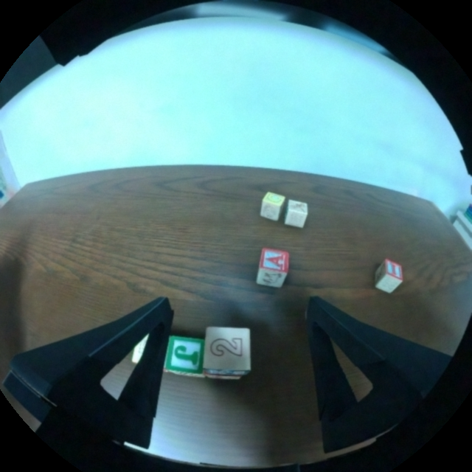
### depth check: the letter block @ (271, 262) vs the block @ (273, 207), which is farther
It's the block.

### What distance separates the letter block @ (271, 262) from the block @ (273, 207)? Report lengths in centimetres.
I get 11.3cm.

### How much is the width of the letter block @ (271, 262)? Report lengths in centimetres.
About 3.1cm across.

